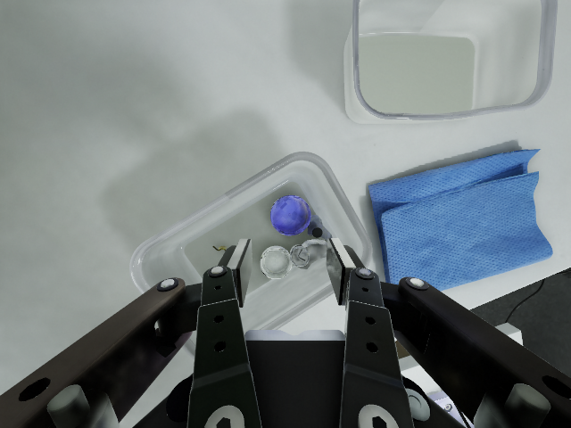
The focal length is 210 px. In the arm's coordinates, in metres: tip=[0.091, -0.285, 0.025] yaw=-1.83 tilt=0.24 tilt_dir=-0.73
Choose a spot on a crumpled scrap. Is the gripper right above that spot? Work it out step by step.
Crumpled scrap: pixel (316, 249)
Spot straight below the gripper: (280, 230)
Gap right in the picture: about 0.036 m
Gap up in the picture: about -0.020 m
Picture right, in the arm's axes = (cos(yaw), sin(yaw)) = (cos(-1.83), sin(-1.83)) = (-0.256, -0.967)
Picture up, in the arm's axes = (-sin(yaw), cos(yaw)) = (0.967, -0.256)
Move = gap right * picture right + gap up * picture up = 0.036 * (-0.256, -0.967) + (-0.020) * (0.967, -0.256) = (-0.029, -0.030) m
New position = tip + move = (0.091, -0.285) + (-0.029, -0.030) = (0.062, -0.315) m
Distance to move = sqrt((-0.029)^2 + (-0.030)^2) = 0.042 m
Lined up (within 0.02 m)? 0.042 >= 0.02, so no
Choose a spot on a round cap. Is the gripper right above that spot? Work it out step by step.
Round cap: pixel (280, 266)
Spot straight below the gripper: (280, 230)
Gap right in the picture: about 0.001 m
Gap up in the picture: about -0.039 m
Picture right, in the arm's axes = (cos(yaw), sin(yaw)) = (cos(-1.83), sin(-1.83)) = (-0.256, -0.967)
Picture up, in the arm's axes = (-sin(yaw), cos(yaw)) = (0.967, -0.256)
Move = gap right * picture right + gap up * picture up = 0.001 * (-0.256, -0.967) + (-0.039) * (0.967, -0.256) = (-0.038, 0.009) m
New position = tip + move = (0.091, -0.285) + (-0.038, 0.009) = (0.053, -0.276) m
Distance to move = sqrt((-0.038)^2 + 0.009^2) = 0.039 m
Lined up (within 0.02 m)? 0.039 >= 0.02, so no
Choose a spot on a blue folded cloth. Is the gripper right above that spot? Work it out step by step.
Blue folded cloth: pixel (463, 201)
Spot straight below the gripper: (280, 230)
Gap right in the picture: about 0.203 m
Gap up in the picture: about 0.026 m
Picture right, in the arm's axes = (cos(yaw), sin(yaw)) = (cos(-1.83), sin(-1.83)) = (-0.256, -0.967)
Picture up, in the arm's axes = (-sin(yaw), cos(yaw)) = (0.967, -0.256)
Move = gap right * picture right + gap up * picture up = 0.203 * (-0.256, -0.967) + 0.026 * (0.967, -0.256) = (-0.027, -0.203) m
New position = tip + move = (0.091, -0.285) + (-0.027, -0.203) = (0.064, -0.488) m
Distance to move = sqrt((-0.027)^2 + (-0.203)^2) = 0.205 m
Lined up (within 0.02 m)? 0.205 >= 0.02, so no
